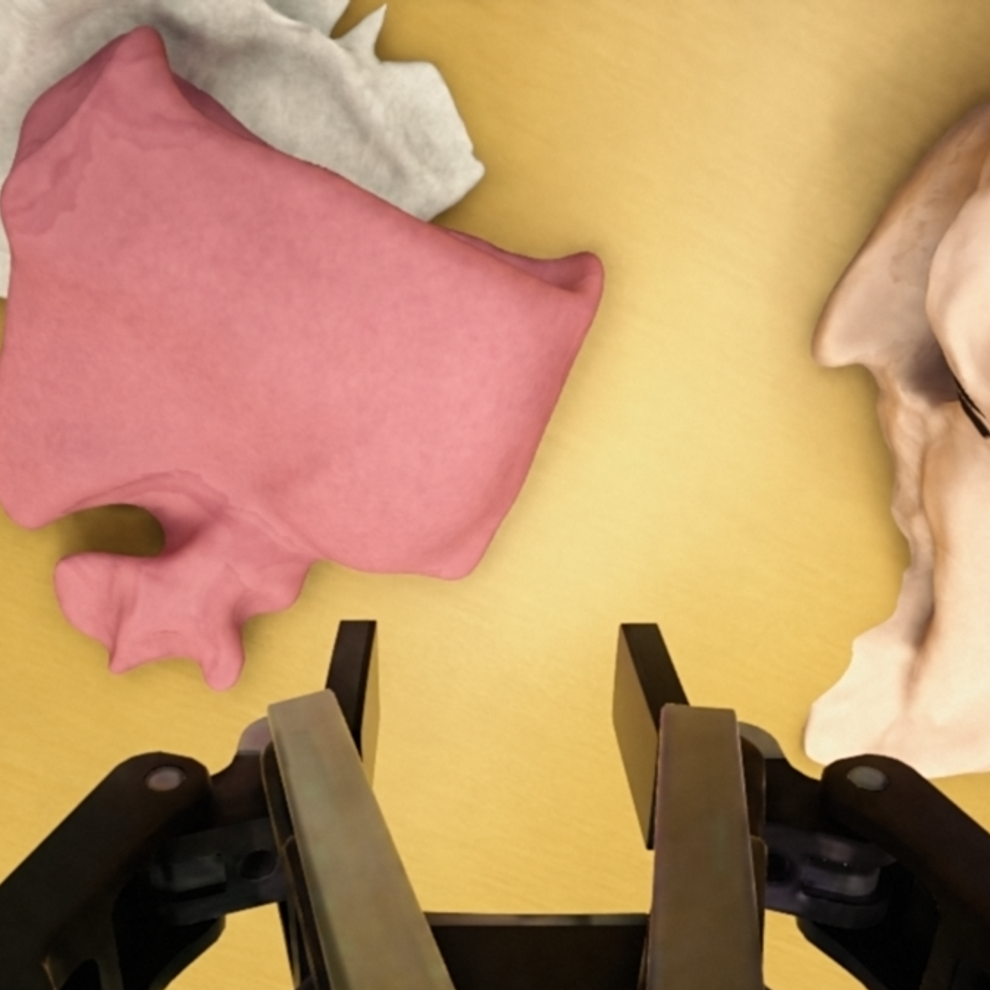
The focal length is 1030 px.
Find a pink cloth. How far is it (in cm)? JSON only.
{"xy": [439, 363], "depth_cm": 28.6}
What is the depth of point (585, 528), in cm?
37.6
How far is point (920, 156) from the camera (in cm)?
32.2
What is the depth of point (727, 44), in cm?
30.9
